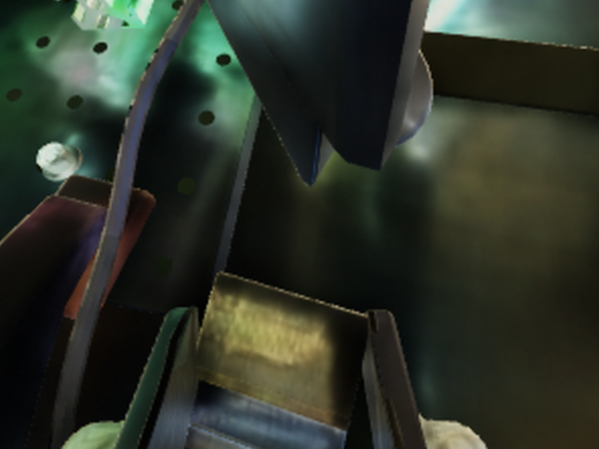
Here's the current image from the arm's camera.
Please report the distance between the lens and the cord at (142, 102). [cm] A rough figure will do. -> 10
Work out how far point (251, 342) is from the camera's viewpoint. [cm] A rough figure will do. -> 11
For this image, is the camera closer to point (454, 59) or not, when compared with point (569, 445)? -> No.
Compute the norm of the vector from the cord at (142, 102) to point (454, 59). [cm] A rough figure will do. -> 11
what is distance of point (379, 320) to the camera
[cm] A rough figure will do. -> 11
